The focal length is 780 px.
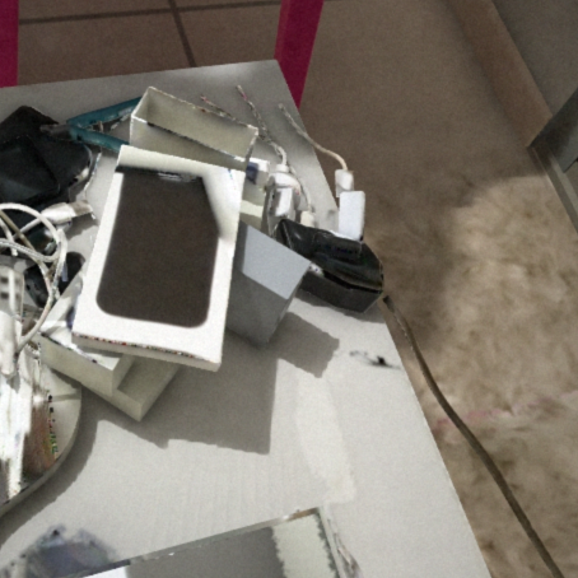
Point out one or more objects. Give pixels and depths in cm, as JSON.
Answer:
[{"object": "white phone box", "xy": [140, 298], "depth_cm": 48.6}]

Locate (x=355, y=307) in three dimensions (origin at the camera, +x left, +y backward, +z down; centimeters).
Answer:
(-5.3, -62.5, 1.5)

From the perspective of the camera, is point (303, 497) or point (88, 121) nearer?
point (303, 497)

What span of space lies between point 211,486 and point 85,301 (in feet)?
0.529

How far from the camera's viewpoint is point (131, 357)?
1.691 feet

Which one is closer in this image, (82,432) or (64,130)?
(82,432)

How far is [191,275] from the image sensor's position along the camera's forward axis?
50.1 cm

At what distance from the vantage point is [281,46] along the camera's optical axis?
955 millimetres

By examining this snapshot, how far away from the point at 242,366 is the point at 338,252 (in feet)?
0.369

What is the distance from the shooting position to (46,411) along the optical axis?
0.504 meters

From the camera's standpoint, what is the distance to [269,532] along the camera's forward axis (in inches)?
20.31

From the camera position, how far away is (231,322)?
0.591 meters

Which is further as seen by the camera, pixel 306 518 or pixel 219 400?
pixel 219 400

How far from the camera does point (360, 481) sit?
1.860ft

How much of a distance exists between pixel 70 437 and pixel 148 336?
0.096 meters

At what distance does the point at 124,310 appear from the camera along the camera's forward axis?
0.479 metres

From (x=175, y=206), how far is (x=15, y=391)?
0.159 meters

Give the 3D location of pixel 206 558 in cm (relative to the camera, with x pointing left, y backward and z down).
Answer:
(5.3, -49.9, 17.4)
